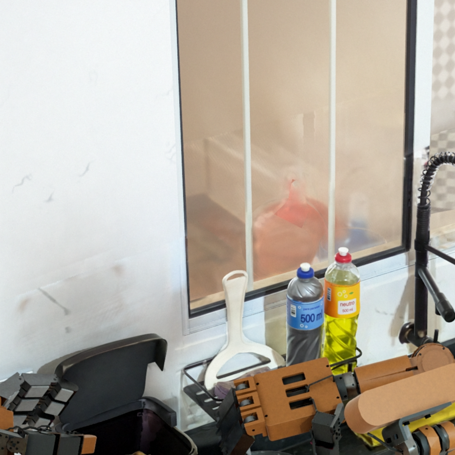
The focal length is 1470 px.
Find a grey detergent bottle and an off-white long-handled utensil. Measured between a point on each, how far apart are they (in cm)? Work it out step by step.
Grey detergent bottle: pixel (309, 335), depth ≈ 256.3 cm
Off-white long-handled utensil: pixel (235, 299), depth ≈ 258.7 cm
Gap in the image plane ≈ 14.3 cm
Depth gap = 258.7 - 256.3 = 2.4 cm
Total distance = √(gap in the image plane² + depth gap²) = √(14.3² + 2.4²) = 14.5 cm
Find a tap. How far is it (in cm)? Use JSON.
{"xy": [417, 335], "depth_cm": 282.6}
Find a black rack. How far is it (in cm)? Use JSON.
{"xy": [214, 404], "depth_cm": 255.4}
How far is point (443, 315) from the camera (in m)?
2.613
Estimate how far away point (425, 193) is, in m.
2.699
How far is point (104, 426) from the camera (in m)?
2.513
